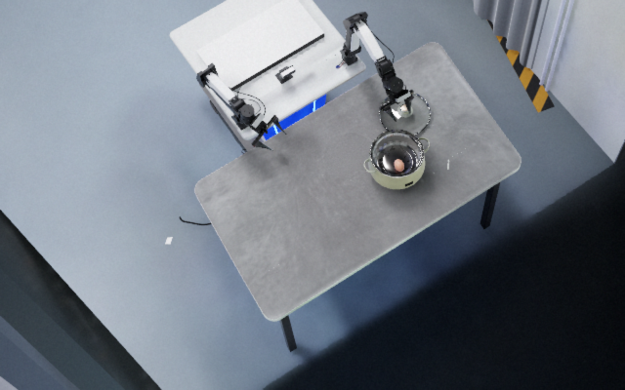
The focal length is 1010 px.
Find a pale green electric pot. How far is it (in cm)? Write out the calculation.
Location: (385, 155)
Endpoints: (386, 187), (407, 131)
Apparent size = sqrt((407 - 386)**2 + (187 - 131)**2) = 60 px
True size ~ 26.6 cm
Depth = focal length * true size / apparent size = 1010 * 26.6 / 60 = 447.8 cm
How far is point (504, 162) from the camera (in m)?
4.50
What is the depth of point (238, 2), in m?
4.94
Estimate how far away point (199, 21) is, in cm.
490.8
